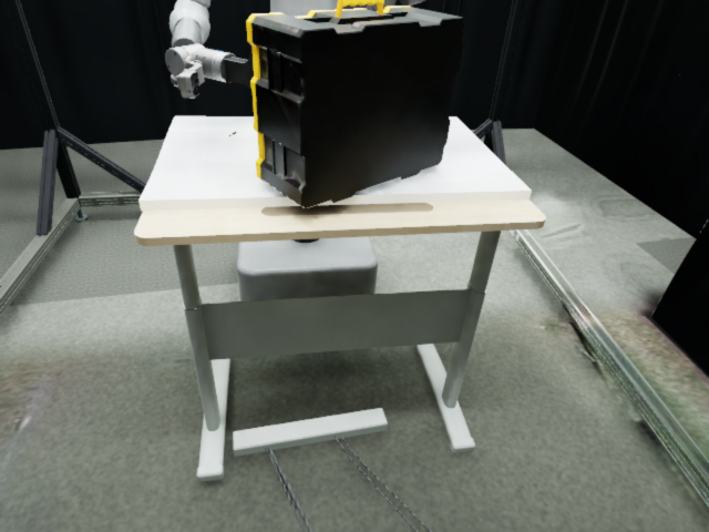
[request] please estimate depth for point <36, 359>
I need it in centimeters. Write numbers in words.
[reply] one hundred fifty-eight centimetres
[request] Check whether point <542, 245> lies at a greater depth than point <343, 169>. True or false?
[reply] true
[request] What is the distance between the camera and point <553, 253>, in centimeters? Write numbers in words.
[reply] two hundred twenty-three centimetres
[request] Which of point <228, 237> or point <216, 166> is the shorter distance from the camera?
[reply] point <228, 237>
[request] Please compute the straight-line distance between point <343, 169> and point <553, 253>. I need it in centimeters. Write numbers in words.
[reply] one hundred sixty-two centimetres
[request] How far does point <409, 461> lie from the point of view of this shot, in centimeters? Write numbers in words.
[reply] one hundred thirty-four centimetres
